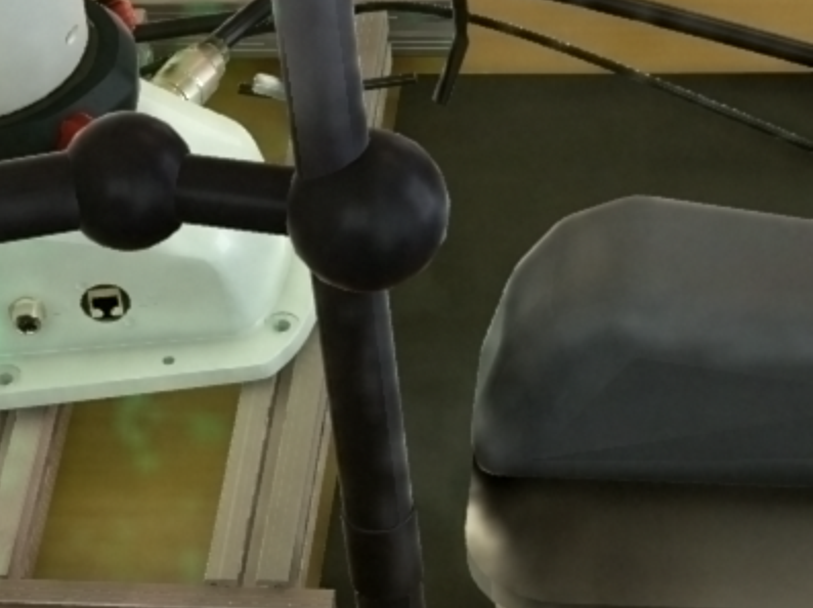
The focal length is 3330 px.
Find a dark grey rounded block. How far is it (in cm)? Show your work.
Position in the image: (644, 351)
Opposite edges: (640, 480), (651, 196)
Apparent size = sqrt((651 - 640)**2 + (480 - 196)**2) = 284 px
Actual size ~ 11.2 cm
Depth = focal length * actual size / apparent size = 3330 * 11.2 / 284 = 131.3 cm
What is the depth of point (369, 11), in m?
1.665
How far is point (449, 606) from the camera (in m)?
1.484
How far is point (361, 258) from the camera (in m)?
1.183
